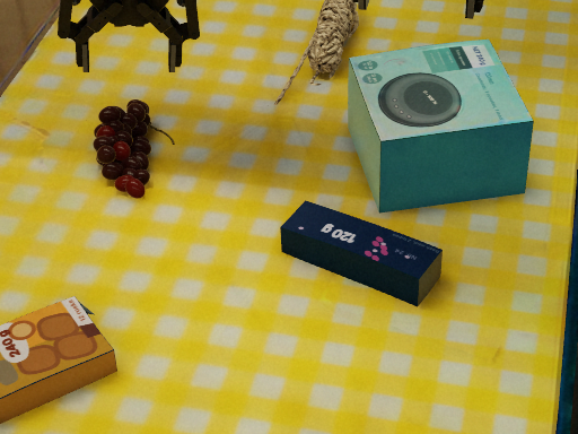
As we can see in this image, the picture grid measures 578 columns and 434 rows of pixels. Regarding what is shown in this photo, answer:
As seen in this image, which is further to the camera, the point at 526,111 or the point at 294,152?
the point at 294,152

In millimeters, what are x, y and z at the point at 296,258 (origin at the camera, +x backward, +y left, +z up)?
(-1273, -8, -42)

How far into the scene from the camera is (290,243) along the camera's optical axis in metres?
1.26

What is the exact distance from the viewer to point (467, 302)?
1.22 metres

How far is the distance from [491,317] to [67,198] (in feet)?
1.58

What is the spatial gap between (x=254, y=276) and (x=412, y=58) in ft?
1.03

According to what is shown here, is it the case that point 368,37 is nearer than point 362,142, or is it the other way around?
point 362,142

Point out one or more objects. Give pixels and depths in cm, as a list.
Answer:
- speckled rope [339, 22]: 155.5 cm
- dark blue carton [335, 239]: 123.7 cm
- teal box [400, 137]: 126.7 cm
- dark red grapes [119, 150]: 136.9 cm

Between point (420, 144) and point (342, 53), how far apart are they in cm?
33.0

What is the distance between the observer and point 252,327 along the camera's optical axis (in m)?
1.20

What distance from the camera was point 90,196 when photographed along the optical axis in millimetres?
1360

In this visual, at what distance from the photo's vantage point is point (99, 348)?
1142 mm

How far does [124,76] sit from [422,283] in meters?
0.53

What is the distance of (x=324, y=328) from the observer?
119.5 centimetres

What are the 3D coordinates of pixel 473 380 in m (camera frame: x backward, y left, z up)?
(-1.139, -0.169, -0.150)

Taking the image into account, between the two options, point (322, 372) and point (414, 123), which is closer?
point (322, 372)

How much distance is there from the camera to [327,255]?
124.5cm

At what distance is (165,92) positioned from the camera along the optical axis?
1.51 m
